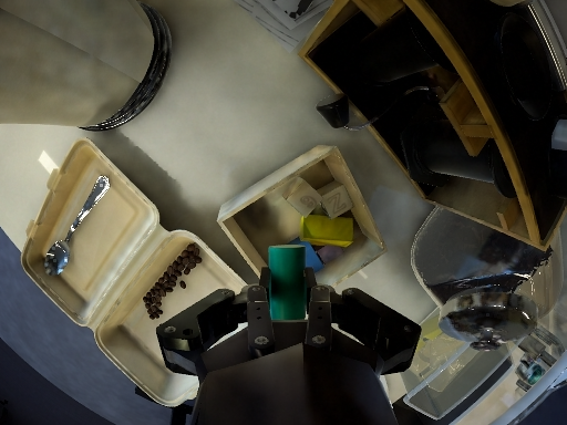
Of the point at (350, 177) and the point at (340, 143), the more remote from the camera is the point at (340, 143).
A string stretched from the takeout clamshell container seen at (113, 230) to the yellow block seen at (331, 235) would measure 26.2 cm.
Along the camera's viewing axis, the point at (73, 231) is 26.4 cm out.
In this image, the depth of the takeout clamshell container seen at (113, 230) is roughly 28.1 cm.
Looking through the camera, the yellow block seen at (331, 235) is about 29.8 cm away.
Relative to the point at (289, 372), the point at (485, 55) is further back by 3.8 cm.
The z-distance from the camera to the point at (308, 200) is 27.9 cm.
